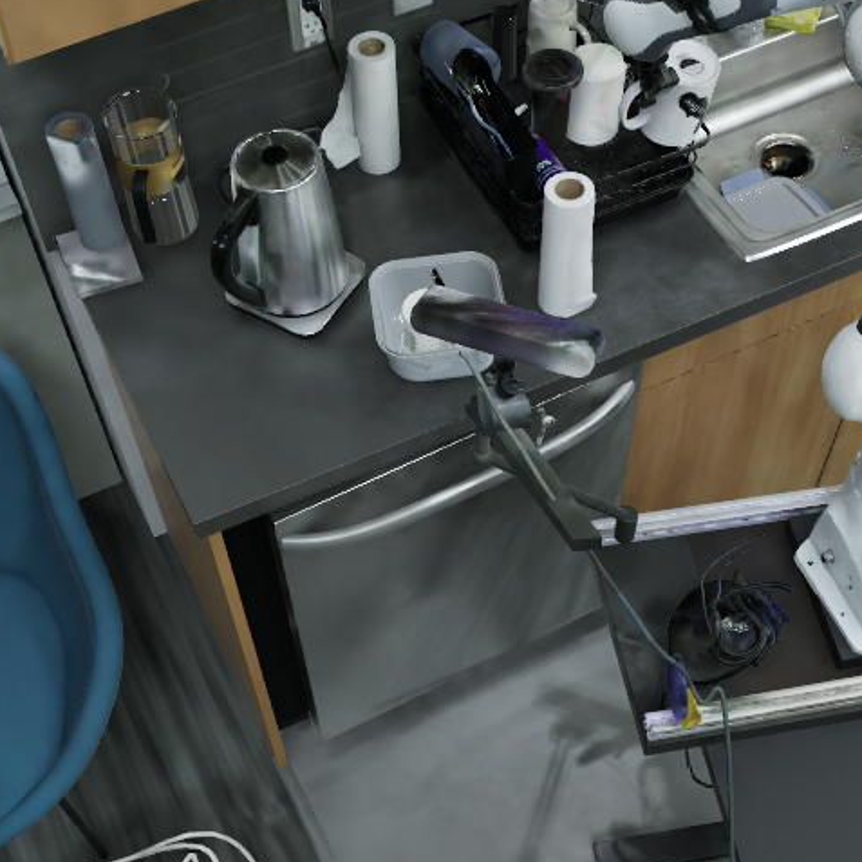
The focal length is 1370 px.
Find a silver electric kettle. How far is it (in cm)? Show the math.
Location: (295, 243)
Opposite edges: (253, 133), (289, 317)
Apparent size = sqrt((289 - 253)^2 + (317 - 133)^2) = 187 px
Physical size: about 25.1 cm
Depth = focal length * physical size / apparent size = 1370 * 25.1 / 187 = 183.9 cm
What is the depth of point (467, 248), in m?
2.018
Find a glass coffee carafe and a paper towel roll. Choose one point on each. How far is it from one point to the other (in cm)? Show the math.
Glass coffee carafe: at (167, 210), depth: about 199.3 cm
Paper towel roll: at (373, 91), depth: about 197.0 cm
Gap in the image plane: about 34.3 cm
Depth gap = 199.3 - 197.0 = 2.3 cm
Total distance = sqrt(gap in the image plane^2 + depth gap^2) = sqrt(34.3^2 + 2.3^2) = 34.4 cm
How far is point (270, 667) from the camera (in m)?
2.315
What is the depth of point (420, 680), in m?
2.442
